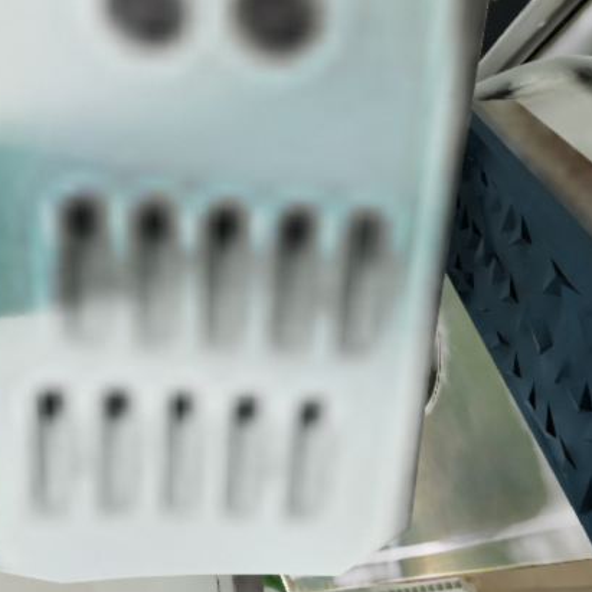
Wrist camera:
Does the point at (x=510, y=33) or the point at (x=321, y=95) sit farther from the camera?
The point at (x=510, y=33).
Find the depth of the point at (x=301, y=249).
8.3 cm.
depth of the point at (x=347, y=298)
8.5 cm.
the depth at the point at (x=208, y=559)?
9.6 cm.
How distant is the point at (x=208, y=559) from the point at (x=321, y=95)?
5.7 cm.
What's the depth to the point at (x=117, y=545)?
9.5 cm.
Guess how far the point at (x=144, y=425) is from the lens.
9.0 cm.
